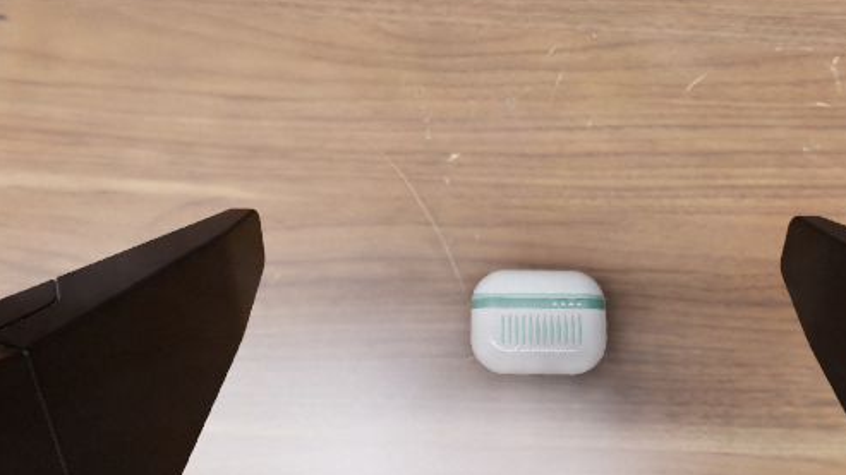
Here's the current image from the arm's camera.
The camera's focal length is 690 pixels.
For the white earbud case at (558, 338), what's the left/right correction for the gripper? Measure in meters. Use signs: + is right. 0.025
If the hand keeps moving straight where it points, how far until the fingertips are level with the white earbud case at (558, 338)? Measure in meters. 0.140
Determine which is closer to the fingertips between the spot at (639, 434) and the spot at (59, 247). spot at (639, 434)
Tell me the sideways offset of the spot at (443, 26) relative to the end effector. Measure in meters. Count right as positive. -0.026
